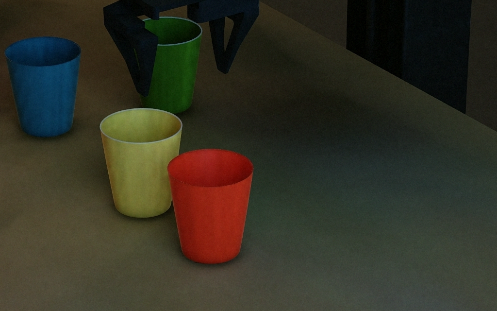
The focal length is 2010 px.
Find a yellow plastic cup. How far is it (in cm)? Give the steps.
Pixel: (137, 165)
Endpoints: (137, 108), (157, 215)
Apparent span = √((157 - 137)² + (215 - 108)²) = 109 px
Actual span ≈ 10.6 cm
Depth = focal length · actual span / apparent span = 2010 · 10.6 / 109 = 195.5 cm
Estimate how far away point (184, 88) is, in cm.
211.2
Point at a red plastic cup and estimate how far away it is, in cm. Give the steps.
Pixel: (223, 208)
Endpoints: (210, 148), (210, 263)
Apparent span = 263 - 148 = 115 px
Actual span ≈ 10.8 cm
Depth = focal length · actual span / apparent span = 2010 · 10.8 / 115 = 188.8 cm
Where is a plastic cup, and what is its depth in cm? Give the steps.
Pixel: (41, 106)
Endpoints: (42, 36), (42, 136)
Apparent span = 136 - 36 = 100 px
Actual span ≈ 10.7 cm
Depth = focal length · actual span / apparent span = 2010 · 10.7 / 100 = 215.1 cm
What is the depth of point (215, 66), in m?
2.24
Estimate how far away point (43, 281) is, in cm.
180.6
